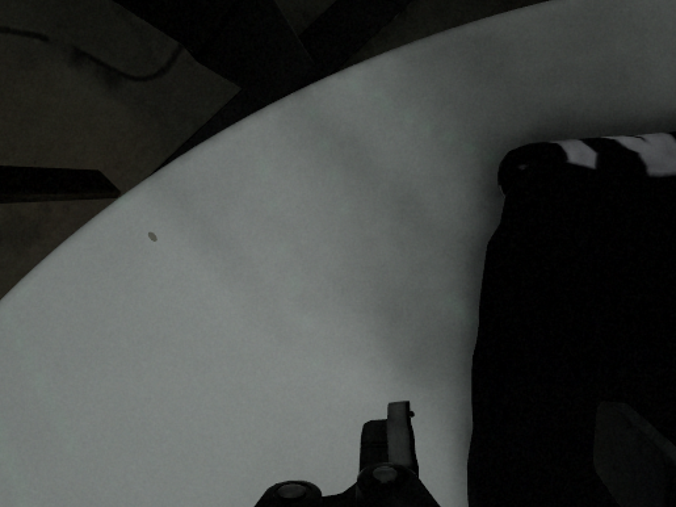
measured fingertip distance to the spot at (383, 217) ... 9 centimeters.
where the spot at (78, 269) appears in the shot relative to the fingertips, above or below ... Above.
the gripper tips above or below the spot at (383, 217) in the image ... Below.
